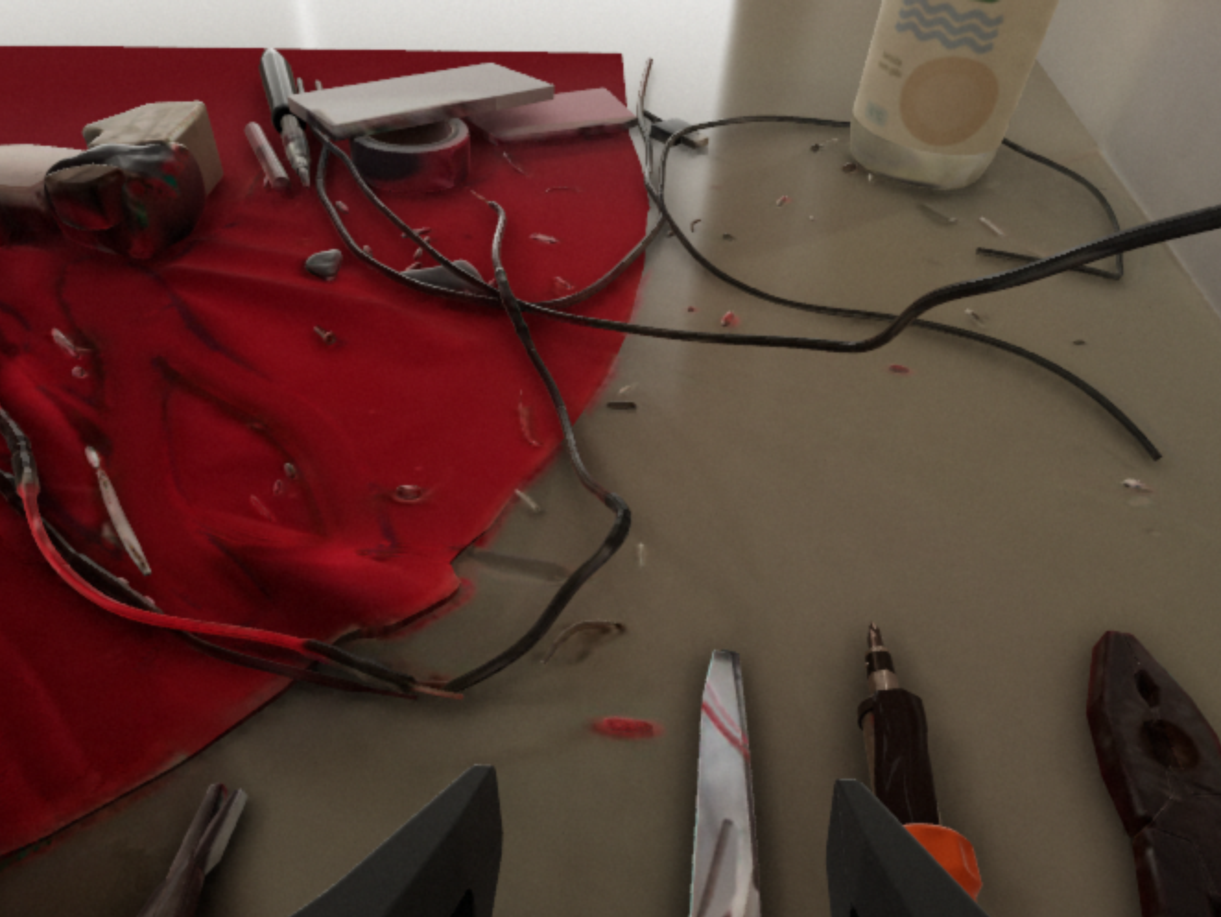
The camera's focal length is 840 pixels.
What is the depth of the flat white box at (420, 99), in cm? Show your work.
Physical size ~ 13.3 cm
Edges: (303, 119), (540, 80)
Size in the image = sqrt((540 - 303)**2 + (119 - 80)**2) = 240 px
Depth = focal length * physical size / size in the image = 840 * 13.3 / 240 = 46.5 cm
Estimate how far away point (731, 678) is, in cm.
23.3
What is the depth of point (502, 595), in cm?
25.6
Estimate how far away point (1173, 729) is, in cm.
23.1
